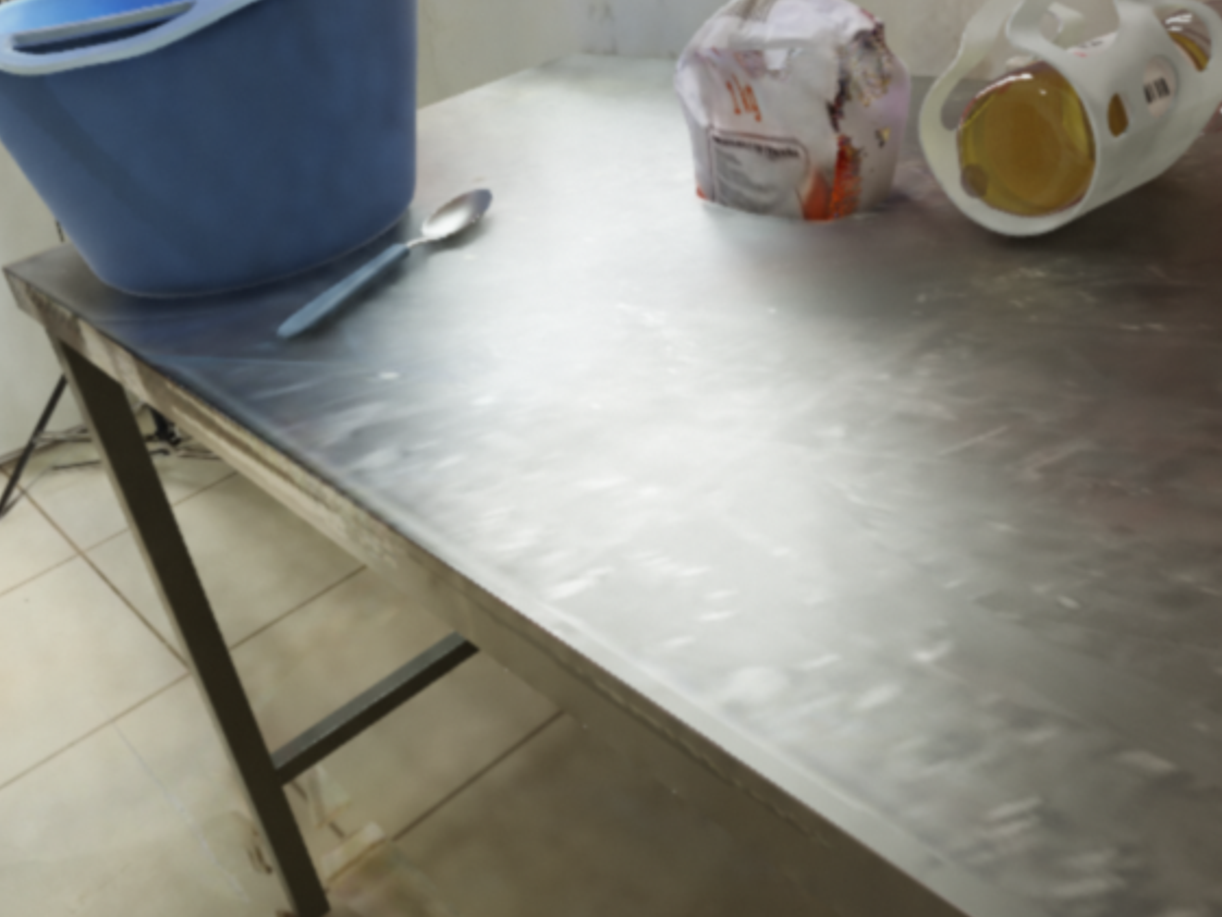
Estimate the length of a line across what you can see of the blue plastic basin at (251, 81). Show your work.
Real size ≈ 25.1 cm
Edges: (17, 165), (418, 76)
Apparent size = √((418 - 17)² + (165 - 76)²) = 411 px
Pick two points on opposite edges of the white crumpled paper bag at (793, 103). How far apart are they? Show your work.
Real size ≈ 13.0 cm
Edges: (680, 103), (907, 103)
Apparent size = 907 - 680 = 227 px
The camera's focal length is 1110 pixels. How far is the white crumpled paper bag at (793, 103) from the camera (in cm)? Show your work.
Distance = focal length × real size / apparent size = 1110 × 13.0 / 227 = 63.6 cm
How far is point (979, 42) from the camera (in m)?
0.566
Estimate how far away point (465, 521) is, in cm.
43.2
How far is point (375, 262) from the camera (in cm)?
66.5
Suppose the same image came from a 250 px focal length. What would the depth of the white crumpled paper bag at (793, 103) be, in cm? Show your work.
Distance = focal length × real size / apparent size = 250 × 13.0 / 227 = 14.3 cm
